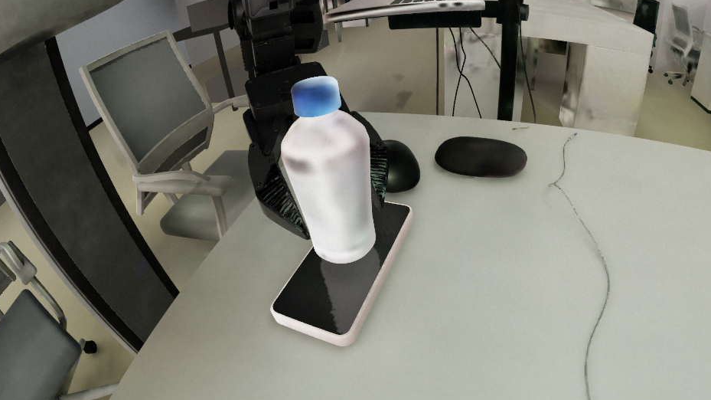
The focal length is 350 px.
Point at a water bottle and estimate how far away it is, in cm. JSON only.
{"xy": [331, 136], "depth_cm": 22.0}
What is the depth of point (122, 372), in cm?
88.4
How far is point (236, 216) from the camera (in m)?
0.922
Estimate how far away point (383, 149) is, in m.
0.300
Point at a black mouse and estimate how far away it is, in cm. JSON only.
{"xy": [470, 158], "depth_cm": 41.6}
